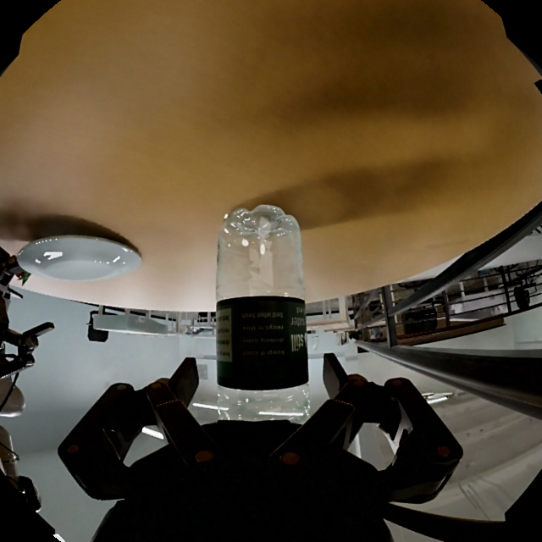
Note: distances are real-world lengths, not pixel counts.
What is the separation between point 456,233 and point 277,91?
238 mm

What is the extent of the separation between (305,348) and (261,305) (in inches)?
1.60

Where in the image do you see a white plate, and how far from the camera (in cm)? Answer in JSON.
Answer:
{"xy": [90, 251], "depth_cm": 17.6}

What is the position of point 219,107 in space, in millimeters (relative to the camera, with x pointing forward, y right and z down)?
(82, -22, -70)

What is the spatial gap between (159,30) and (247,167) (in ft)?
0.28

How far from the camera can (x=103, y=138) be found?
0.278 feet

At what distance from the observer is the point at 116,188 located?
12.5cm

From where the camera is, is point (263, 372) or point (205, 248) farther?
point (205, 248)

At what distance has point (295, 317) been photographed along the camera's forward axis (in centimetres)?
13.9

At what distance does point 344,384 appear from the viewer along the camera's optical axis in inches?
4.16

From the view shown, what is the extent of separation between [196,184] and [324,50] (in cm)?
10.4

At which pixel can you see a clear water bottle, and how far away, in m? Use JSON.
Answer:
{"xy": [259, 276], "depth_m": 0.138}

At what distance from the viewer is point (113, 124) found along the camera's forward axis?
0.260 ft

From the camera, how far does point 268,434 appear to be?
73 mm

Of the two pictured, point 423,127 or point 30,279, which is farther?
point 30,279

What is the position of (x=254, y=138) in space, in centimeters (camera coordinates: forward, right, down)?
(10.2, -0.8, -6.4)

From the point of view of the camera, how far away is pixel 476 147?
0.09 metres

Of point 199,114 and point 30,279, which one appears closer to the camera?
point 199,114

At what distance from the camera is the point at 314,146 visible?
0.354 feet
